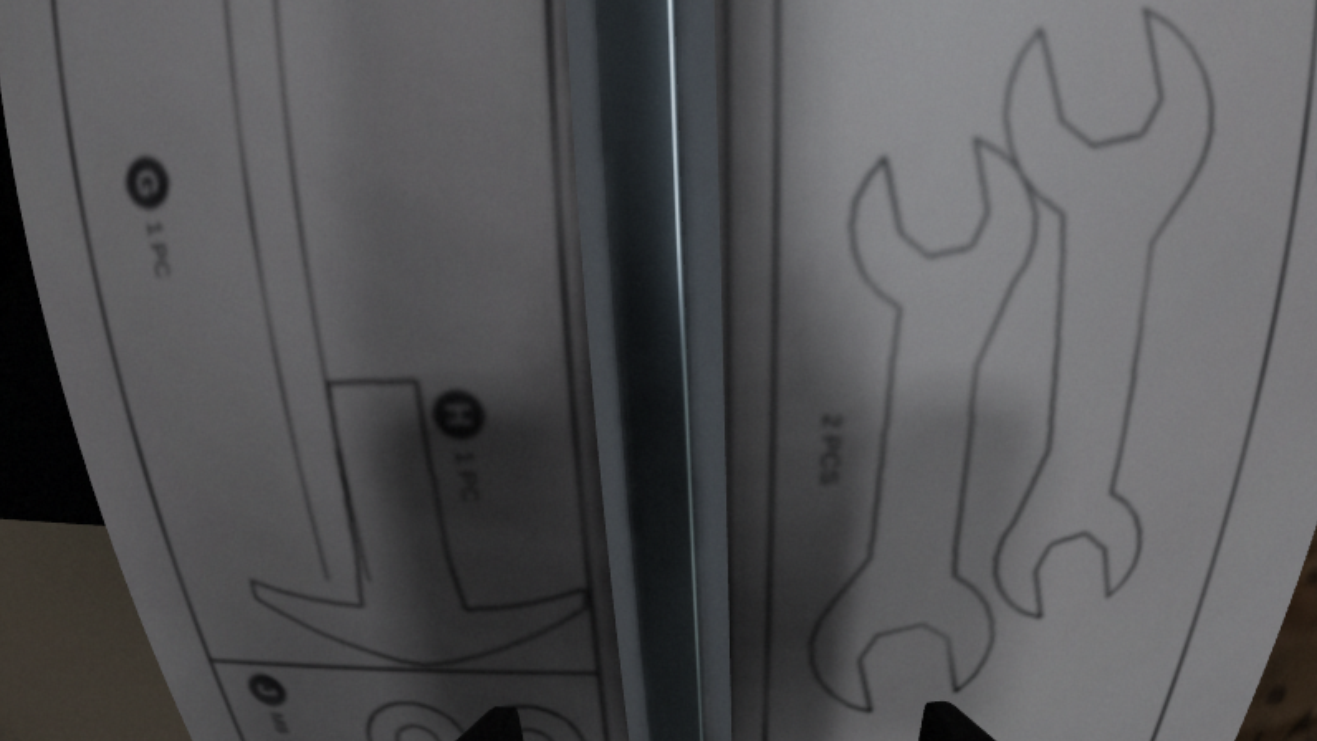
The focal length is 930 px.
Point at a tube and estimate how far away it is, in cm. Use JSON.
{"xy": [613, 20], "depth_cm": 9.7}
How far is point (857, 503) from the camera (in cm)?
14.7
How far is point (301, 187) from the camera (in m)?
0.120
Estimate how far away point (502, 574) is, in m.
0.152
